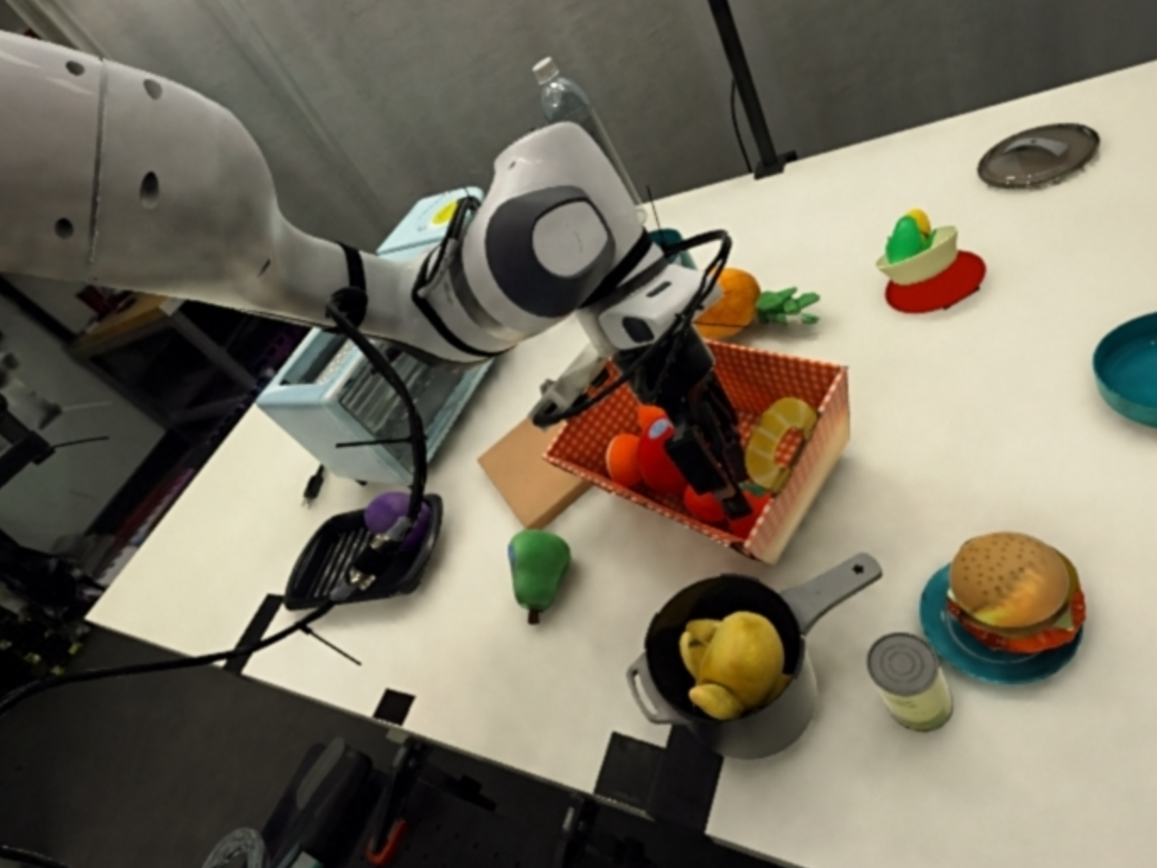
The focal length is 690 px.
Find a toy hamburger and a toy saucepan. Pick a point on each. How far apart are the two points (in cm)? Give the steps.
Toy hamburger: pixel (1029, 595), depth ≈ 43.7 cm
Toy saucepan: pixel (773, 727), depth ≈ 47.2 cm
Difference across the image ≈ 18.1 cm
Depth difference = 47.2 - 43.7 = 3.5 cm
Straight-line distance = sqrt(difference across the image^2 + depth difference^2) = sqrt(18.1^2 + 3.5^2) = 18.4 cm
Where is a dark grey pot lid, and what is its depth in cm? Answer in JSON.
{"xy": [1046, 157], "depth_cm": 75.8}
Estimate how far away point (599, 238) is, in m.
0.486
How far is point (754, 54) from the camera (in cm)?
135.6
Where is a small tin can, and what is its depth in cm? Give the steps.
Position in the image: (913, 691)
Edges: (887, 633), (935, 729)
Apparent span = sqrt((935 - 887)^2 + (729 - 633)^2) = 107 px
Real span ≈ 7.4 cm
Distance = focal length * real span / apparent span = 690 * 7.4 / 107 = 47.7 cm
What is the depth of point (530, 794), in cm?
142.6
